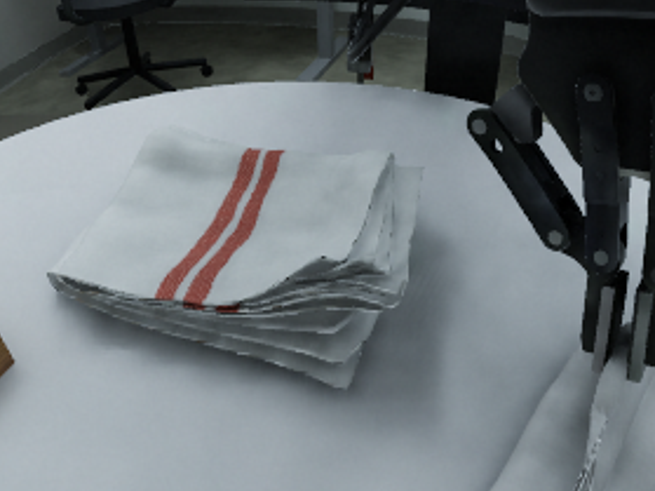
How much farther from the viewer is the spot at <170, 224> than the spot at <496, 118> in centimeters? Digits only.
10.1
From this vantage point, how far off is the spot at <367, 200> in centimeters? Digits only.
28.7
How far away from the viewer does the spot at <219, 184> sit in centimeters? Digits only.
33.2
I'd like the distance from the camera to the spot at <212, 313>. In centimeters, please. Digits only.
25.4
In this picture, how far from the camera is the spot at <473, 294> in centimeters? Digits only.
30.1
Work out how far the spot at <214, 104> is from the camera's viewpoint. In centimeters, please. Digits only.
48.8
